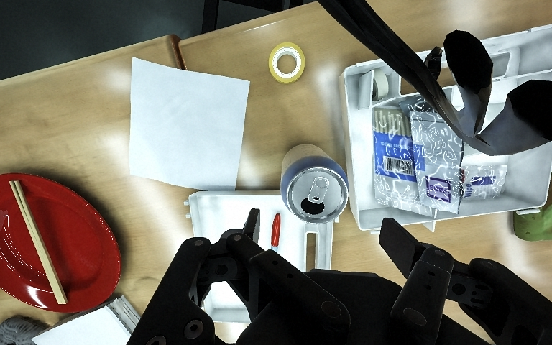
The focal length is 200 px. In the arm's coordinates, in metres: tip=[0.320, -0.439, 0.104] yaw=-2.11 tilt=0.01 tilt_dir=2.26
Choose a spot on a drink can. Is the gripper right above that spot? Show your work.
Drink can: at (317, 192)
Going straight down, the gripper lands at: (313, 205)
Offset right in the image ≈ 0.001 m
Offset up in the image ≈ 0.014 m
Image right, in the arm's axes = (cos(yaw), sin(yaw)) = (cos(-2.11), sin(-2.11)) = (-0.513, -0.858)
Image up, in the arm's axes = (-sin(yaw), cos(yaw)) = (0.858, -0.513)
Move = offset right * image right + offset up * image up = 0.001 * (-0.513, -0.858) + 0.014 * (0.858, -0.513) = (0.011, -0.008) m
New position = tip + move = (0.320, -0.439) + (0.011, -0.008) = (0.331, -0.447) m
Length of the move = sqrt(0.011^2 + (-0.008)^2) = 0.014 m
Lined up (within 0.02 m)? 0.014 < 0.02, so yes
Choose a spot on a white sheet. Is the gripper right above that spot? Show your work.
White sheet: at (172, 101)
Going straight down, the gripper lands at: (313, 205)
Offset right in the image ≈ -0.187 m
Offset up in the image ≈ 0.089 m
Image right, in the arm's axes = (cos(yaw), sin(yaw)) = (cos(-2.11), sin(-2.11)) = (-0.513, -0.858)
Image up, in the arm's axes = (-sin(yaw), cos(yaw)) = (0.858, -0.513)
Move = offset right * image right + offset up * image up = -0.187 * (-0.513, -0.858) + 0.089 * (0.858, -0.513) = (0.172, 0.115) m
New position = tip + move = (0.320, -0.439) + (0.172, 0.115) = (0.492, -0.324) m
Length of the move = sqrt(0.172^2 + 0.115^2) = 0.207 m
Lined up (within 0.02 m)? 0.207 >= 0.02, so no
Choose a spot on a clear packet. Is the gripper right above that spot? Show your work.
Clear packet: at (445, 190)
Going straight down, the gripper lands at: (313, 205)
Offset right in the image ≈ 0.170 m
Offset up in the image ≈ 0.002 m
Image right, in the arm's axes = (cos(yaw), sin(yaw)) = (cos(-2.11), sin(-2.11)) = (-0.513, -0.858)
Image up, in the arm's axes = (-sin(yaw), cos(yaw)) = (0.858, -0.513)
Move = offset right * image right + offset up * image up = 0.170 * (-0.513, -0.858) + 0.002 * (0.858, -0.513) = (-0.085, -0.147) m
New position = tip + move = (0.320, -0.439) + (-0.085, -0.147) = (0.235, -0.586) m
Length of the move = sqrt((-0.085)^2 + (-0.147)^2) = 0.170 m
Lined up (within 0.02 m)? 0.170 >= 0.02, so no
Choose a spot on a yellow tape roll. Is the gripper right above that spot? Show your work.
Yellow tape roll: at (274, 60)
Going straight down, the gripper lands at: (313, 205)
Offset right in the image ≈ -0.050 m
Offset up in the image ≈ 0.144 m
Image right, in the arm's axes = (cos(yaw), sin(yaw)) = (cos(-2.11), sin(-2.11)) = (-0.513, -0.858)
Image up, in the arm's axes = (-sin(yaw), cos(yaw)) = (0.858, -0.513)
Move = offset right * image right + offset up * image up = -0.050 * (-0.513, -0.858) + 0.144 * (0.858, -0.513) = (0.149, -0.031) m
New position = tip + move = (0.320, -0.439) + (0.149, -0.031) = (0.469, -0.470) m
Length of the move = sqrt(0.149^2 + (-0.031)^2) = 0.152 m
Lined up (within 0.02 m)? 0.152 >= 0.02, so no
